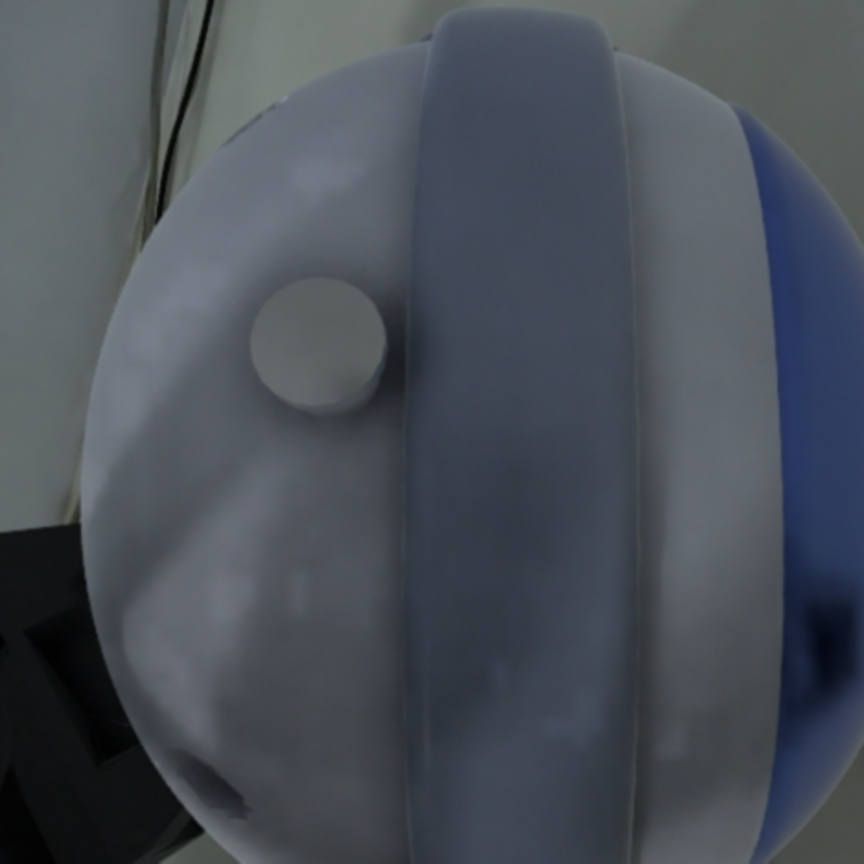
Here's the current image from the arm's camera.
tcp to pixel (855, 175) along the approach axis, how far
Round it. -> approx. 16 cm
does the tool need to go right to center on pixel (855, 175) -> yes
